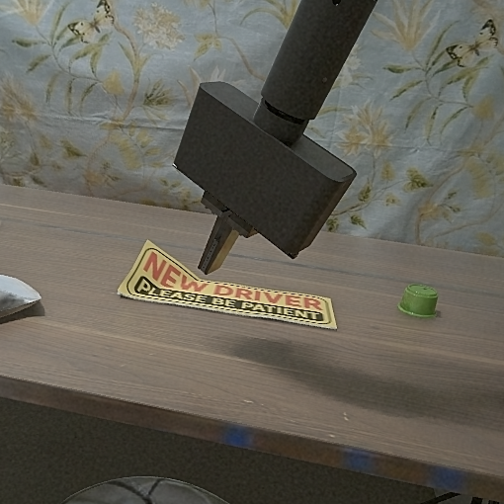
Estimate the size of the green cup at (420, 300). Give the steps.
Actual span ≈ 4.3 cm
Edge pixels: (402, 298), (436, 303)
Apparent span = √((436 − 402)² + (303 − 298)²) = 34 px
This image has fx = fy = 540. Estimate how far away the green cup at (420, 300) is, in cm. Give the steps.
Distance = focal length × actual span / apparent span = 540 × 4.3 / 34 = 68.3 cm
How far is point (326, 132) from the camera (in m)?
1.035
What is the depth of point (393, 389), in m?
0.524
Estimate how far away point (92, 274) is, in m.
0.732
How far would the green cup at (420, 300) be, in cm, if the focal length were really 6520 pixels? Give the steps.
Distance = focal length × actual span / apparent span = 6520 × 4.3 / 34 = 824.6 cm
